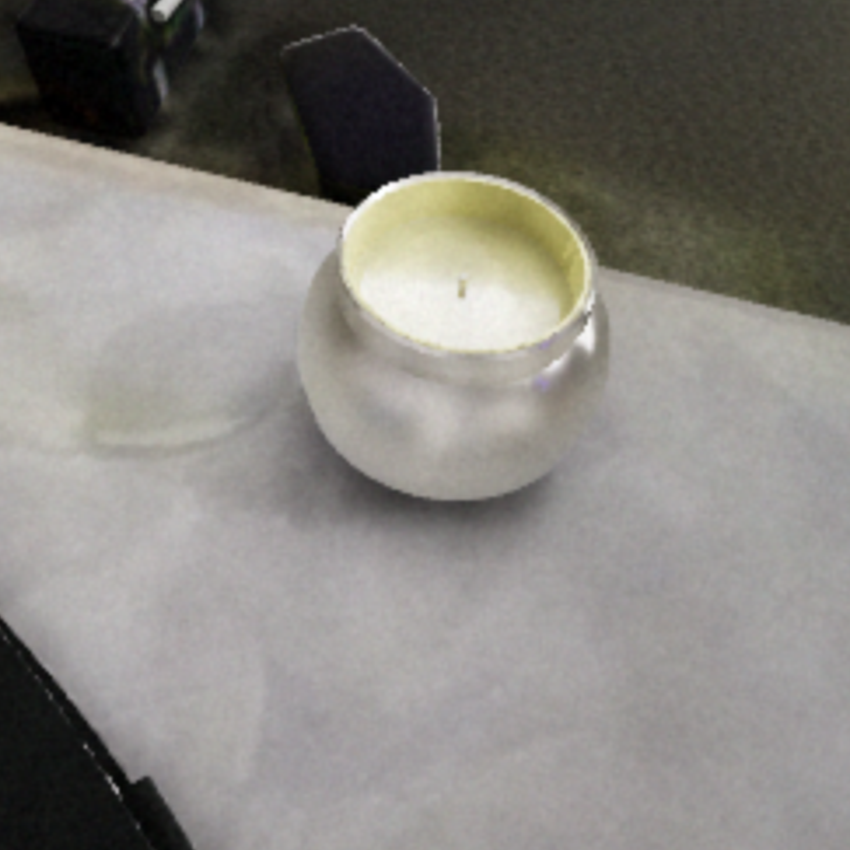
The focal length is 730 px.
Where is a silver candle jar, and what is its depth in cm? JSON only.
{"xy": [414, 390], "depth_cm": 17.3}
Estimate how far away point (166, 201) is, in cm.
26.6
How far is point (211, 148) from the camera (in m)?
0.967
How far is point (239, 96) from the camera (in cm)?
103.0
